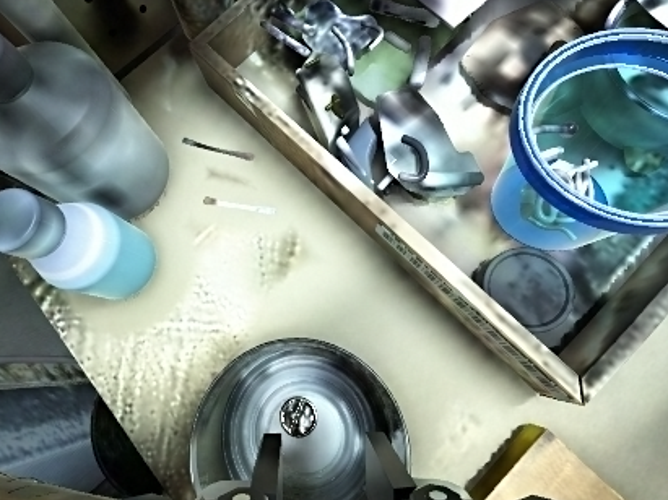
Input: How far apart are the fingertips and the light blue bottle @ (124, 249), in centimetres?
Output: ~12.3 centimeters
Input: How distant is the grey bottle @ (106, 146) from the gripper fingertips, in centimetres?
Output: ~15.0 centimeters
Input: To line the hand up with pixel (207, 340), how far left or right, and how far up or down, in centimetres?
Output: left: 5.5 centimeters and up: 2.9 centimeters
Input: left or right for pixel (340, 25)
Output: right
Input: State whether pixel (581, 4) appears left or right of the gripper.
Output: right
Input: Along the gripper's forward direction, how far do the fingertips have left to pixel (581, 4), in centimetres?
Output: ~7.0 centimeters
Input: How much higher or lower than the tool line is pixel (340, 25), as seen by the wrist camera, in centimetres?
Output: up: 19.3 centimeters
